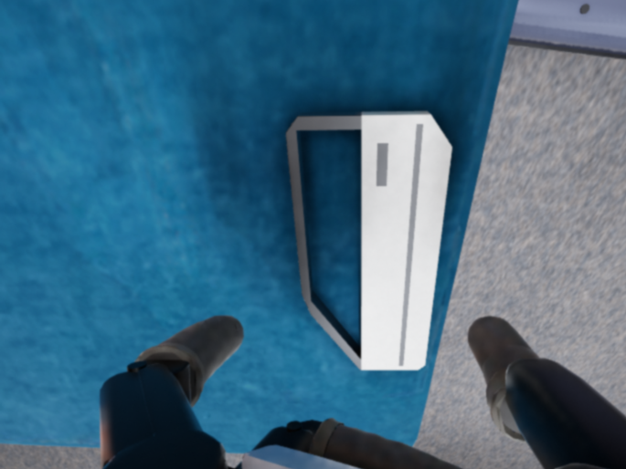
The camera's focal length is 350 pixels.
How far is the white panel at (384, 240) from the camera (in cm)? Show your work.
Real size ≈ 7.5 cm
Opposite edges: (296, 240), (440, 240)
Size in the image = 440 − 296 = 144 px
Depth = focal length × real size / size in the image = 350 × 7.5 / 144 = 18.2 cm
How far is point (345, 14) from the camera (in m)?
0.145
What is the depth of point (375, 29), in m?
0.147
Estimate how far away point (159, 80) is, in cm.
15.8
